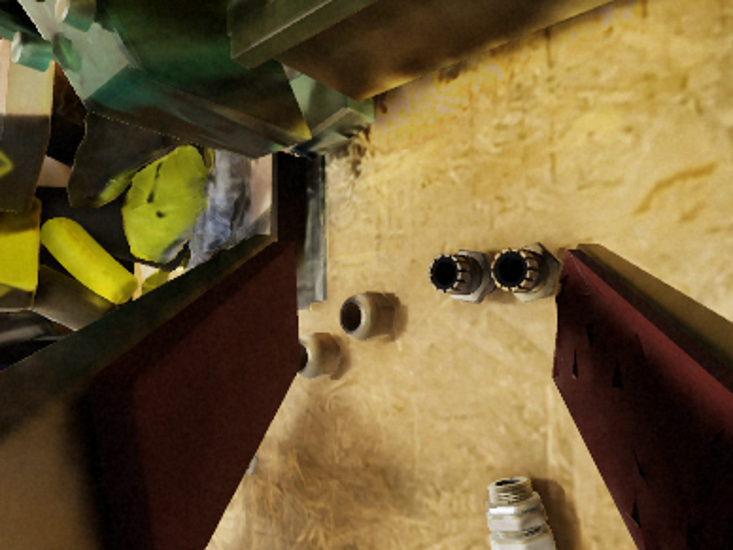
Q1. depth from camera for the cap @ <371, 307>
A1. 29.1 centimeters

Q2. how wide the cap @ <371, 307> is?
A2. 3.4 centimeters

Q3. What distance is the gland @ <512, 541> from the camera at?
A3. 21.8 centimeters

